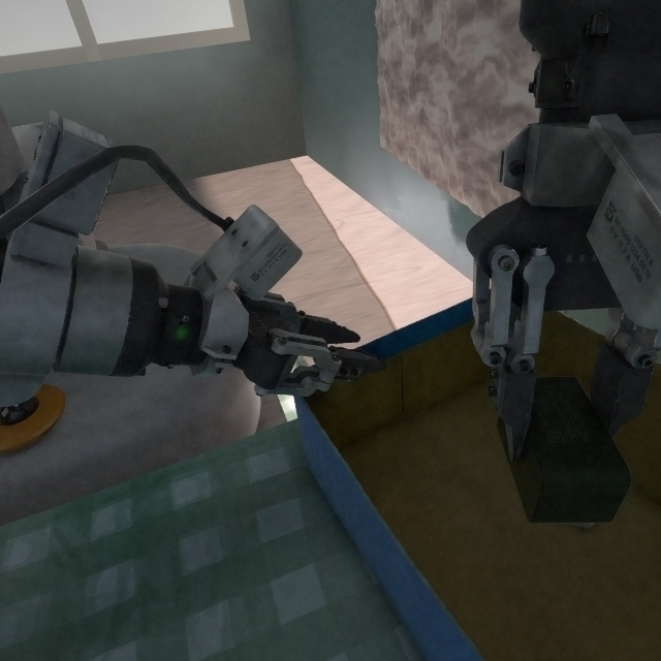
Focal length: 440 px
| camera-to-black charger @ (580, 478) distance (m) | 0.189 |
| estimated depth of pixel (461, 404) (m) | 0.452 |
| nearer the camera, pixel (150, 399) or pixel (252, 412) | pixel (150, 399) |
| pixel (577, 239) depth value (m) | 0.162 |
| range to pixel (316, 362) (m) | 0.286 |
